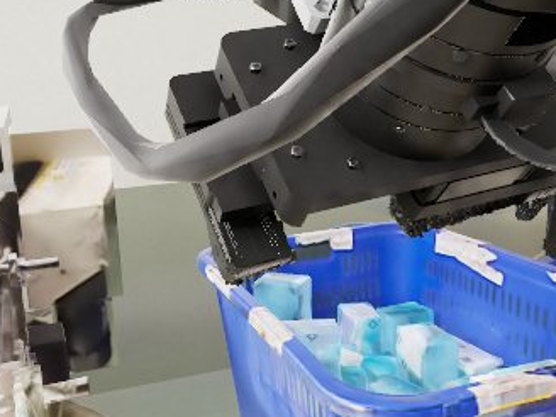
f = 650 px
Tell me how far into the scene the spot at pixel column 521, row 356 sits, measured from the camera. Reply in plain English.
It's 1.12 m away.
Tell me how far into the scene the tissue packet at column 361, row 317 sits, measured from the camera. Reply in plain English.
It's 1.27 m away.
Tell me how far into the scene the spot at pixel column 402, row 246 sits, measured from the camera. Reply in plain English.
It's 1.40 m away.
